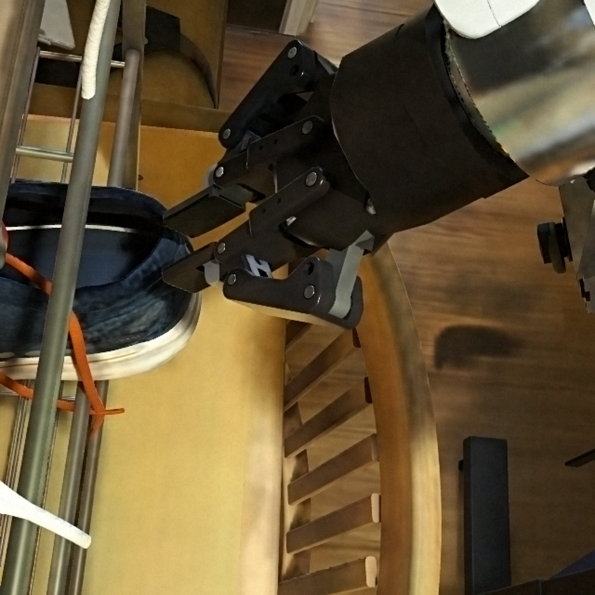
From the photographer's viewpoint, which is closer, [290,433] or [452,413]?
[290,433]

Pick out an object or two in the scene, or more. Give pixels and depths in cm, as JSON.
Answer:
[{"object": "metal shoe rack", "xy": [23, 54], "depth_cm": 17.6}]

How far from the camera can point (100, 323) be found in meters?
0.500

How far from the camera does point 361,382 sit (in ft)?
2.621

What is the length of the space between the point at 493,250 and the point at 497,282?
67 millimetres

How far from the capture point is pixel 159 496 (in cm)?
76.1

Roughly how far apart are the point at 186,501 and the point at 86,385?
0.836ft

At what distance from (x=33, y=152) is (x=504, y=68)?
0.207 m

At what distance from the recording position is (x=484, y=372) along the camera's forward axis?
5.555 feet

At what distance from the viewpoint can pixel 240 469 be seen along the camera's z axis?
0.782m

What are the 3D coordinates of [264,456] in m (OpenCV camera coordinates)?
(-0.028, 0.135, 0.790)

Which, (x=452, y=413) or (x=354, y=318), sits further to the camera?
(x=452, y=413)

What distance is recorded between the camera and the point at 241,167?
412 mm

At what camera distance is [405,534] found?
69.4cm

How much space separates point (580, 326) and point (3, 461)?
128.0 centimetres

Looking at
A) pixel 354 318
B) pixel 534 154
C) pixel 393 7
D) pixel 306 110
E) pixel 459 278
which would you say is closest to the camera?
pixel 534 154

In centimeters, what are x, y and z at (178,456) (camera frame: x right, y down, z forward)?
(-10.0, 13.2, 77.7)

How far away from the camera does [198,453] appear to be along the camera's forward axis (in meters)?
0.781
